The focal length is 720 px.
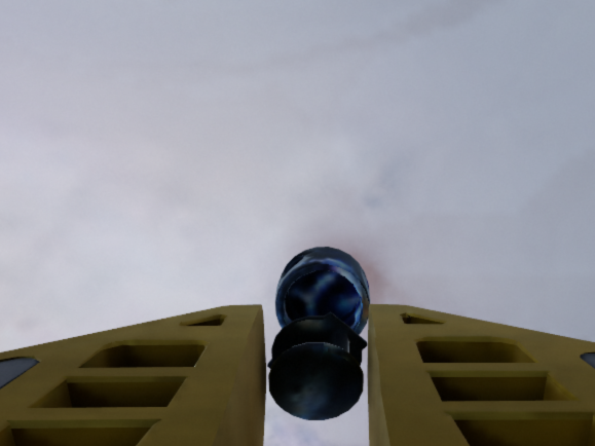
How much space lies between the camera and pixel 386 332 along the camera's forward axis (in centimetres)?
7.9

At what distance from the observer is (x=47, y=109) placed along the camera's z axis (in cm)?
12.6

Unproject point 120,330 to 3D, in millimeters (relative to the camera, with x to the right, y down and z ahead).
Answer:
(-20, 12, 82)

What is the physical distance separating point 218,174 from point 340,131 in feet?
0.075

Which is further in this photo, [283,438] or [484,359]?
[283,438]

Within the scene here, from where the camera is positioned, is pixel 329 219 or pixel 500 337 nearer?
pixel 500 337

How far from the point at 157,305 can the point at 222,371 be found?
0.071 m

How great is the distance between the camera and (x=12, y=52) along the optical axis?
0.124m

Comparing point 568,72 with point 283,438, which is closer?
point 568,72

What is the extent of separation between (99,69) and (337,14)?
1.62 inches

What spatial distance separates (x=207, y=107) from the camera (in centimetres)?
12.4

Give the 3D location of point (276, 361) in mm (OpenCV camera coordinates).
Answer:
(-3, 19, 96)

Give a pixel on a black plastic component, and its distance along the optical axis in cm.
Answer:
(306, 384), 9.6 cm

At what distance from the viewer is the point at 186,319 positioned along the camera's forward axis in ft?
0.285

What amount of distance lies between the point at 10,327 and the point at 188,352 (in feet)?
0.238

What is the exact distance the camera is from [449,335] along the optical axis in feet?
0.253

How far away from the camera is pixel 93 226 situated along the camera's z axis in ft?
0.428

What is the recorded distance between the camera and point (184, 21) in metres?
0.122
